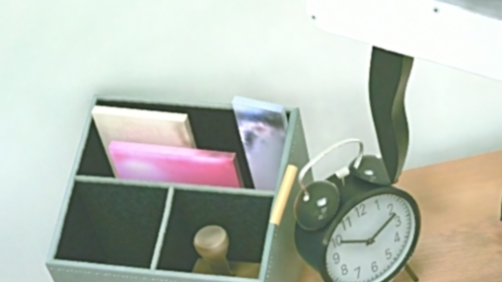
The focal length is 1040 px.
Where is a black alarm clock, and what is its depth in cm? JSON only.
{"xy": [347, 233], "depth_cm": 78.4}
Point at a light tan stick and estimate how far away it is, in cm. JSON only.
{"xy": [277, 218], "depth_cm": 79.1}
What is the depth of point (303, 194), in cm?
77.9
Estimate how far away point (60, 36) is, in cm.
83.5
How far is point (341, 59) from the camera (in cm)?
90.4
